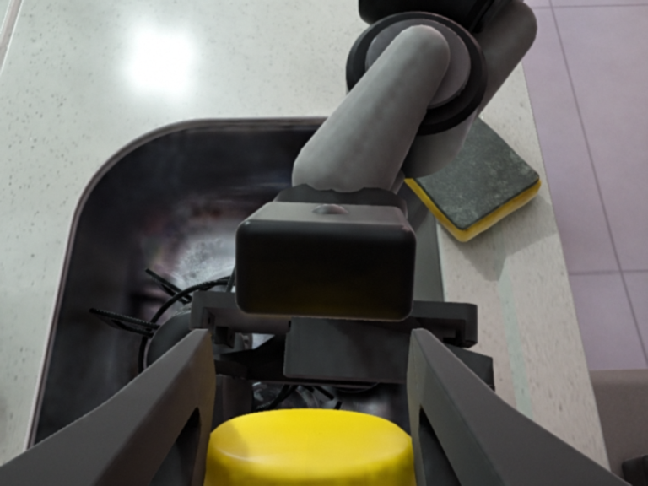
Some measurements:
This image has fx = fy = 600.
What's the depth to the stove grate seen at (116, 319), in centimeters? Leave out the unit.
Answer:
49
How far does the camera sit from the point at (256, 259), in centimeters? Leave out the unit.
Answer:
14
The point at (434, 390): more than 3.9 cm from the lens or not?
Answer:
Yep.
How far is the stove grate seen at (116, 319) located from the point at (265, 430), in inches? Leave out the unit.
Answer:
16
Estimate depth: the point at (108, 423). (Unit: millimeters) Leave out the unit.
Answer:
74
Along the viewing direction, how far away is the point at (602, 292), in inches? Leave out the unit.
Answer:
51
